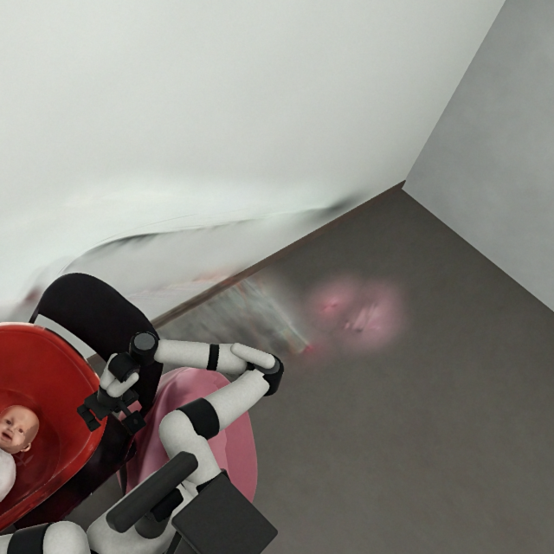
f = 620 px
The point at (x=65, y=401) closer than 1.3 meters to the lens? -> No.
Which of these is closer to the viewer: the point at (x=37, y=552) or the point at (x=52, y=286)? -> point at (x=37, y=552)
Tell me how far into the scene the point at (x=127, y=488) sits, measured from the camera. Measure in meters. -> 1.98
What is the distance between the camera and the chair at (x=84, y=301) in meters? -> 1.72
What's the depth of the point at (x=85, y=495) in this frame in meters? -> 1.68
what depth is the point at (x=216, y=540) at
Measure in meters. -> 0.91
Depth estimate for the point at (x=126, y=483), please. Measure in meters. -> 1.96
